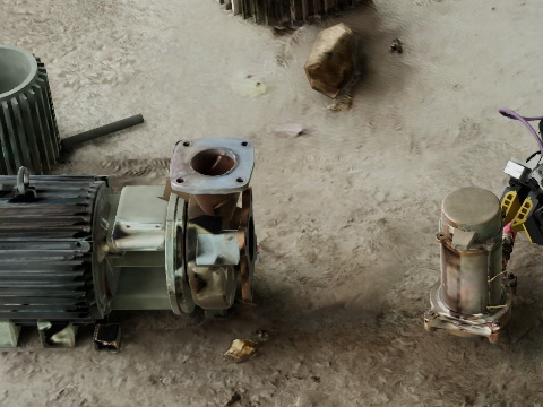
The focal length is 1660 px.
Prompt: Does the camera see the golden-brown faceted chunk at (334, 66) from a shorter distance than the point at (234, 211)?
Response: no

Prompt: The golden-brown faceted chunk at (334, 66) and the rusty beige water pump at (470, 224): distance? Use cm. Roughly is fine.
Response: approx. 91 centimeters

Prompt: how far away is the rusty beige water pump at (470, 224) from the camera in this shot
Use cm. Roughly is fine.
Response: approx. 285 centimeters

Prompt: Depth ordering question: the golden-brown flake at (238, 352) in front of the dark rod at (127, 124) relative to the camera?
Response: yes

